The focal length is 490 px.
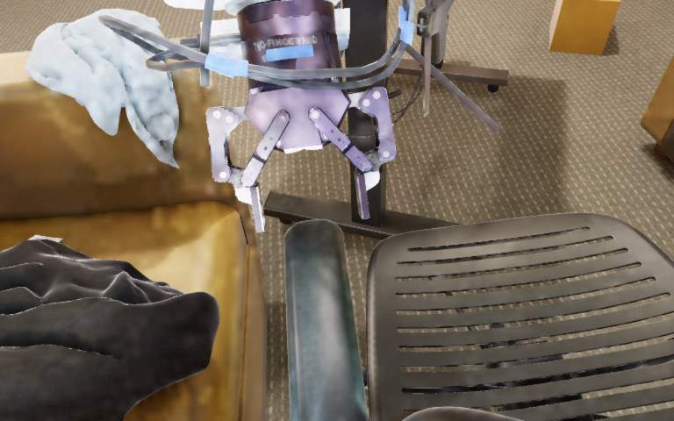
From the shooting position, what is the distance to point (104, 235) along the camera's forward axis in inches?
31.76

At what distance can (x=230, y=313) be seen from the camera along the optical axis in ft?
2.421

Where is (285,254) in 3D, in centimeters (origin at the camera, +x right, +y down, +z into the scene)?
(-4.3, 3.7, 41.2)

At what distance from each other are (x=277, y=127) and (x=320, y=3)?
0.313 ft

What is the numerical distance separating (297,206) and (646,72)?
1494mm

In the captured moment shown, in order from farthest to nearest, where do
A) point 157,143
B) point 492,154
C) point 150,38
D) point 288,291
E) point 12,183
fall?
1. point 492,154
2. point 12,183
3. point 157,143
4. point 288,291
5. point 150,38

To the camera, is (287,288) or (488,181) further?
(488,181)

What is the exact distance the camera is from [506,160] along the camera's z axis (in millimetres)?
1559

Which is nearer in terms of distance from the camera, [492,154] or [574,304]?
[574,304]

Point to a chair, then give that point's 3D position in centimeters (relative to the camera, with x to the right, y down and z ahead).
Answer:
(524, 373), at (22.8, 19.8, 60.1)

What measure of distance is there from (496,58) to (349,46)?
4.245ft

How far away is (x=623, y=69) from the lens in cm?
190.2

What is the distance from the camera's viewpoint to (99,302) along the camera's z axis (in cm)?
54.9

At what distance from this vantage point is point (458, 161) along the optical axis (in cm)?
156.6

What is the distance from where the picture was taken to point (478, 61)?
2.003 meters

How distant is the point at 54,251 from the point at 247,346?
0.331 meters

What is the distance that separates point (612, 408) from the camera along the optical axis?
568mm

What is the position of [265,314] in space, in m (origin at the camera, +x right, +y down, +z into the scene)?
(-0.156, 0.226, 1.072)
